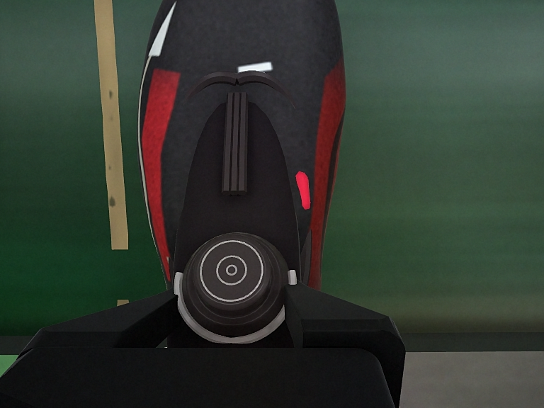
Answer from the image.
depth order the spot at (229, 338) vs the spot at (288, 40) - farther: the spot at (288, 40)
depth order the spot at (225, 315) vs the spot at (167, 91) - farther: the spot at (167, 91)
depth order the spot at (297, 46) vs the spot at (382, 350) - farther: the spot at (297, 46)
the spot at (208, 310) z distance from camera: 13 centimetres
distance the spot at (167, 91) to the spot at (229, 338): 10 centimetres
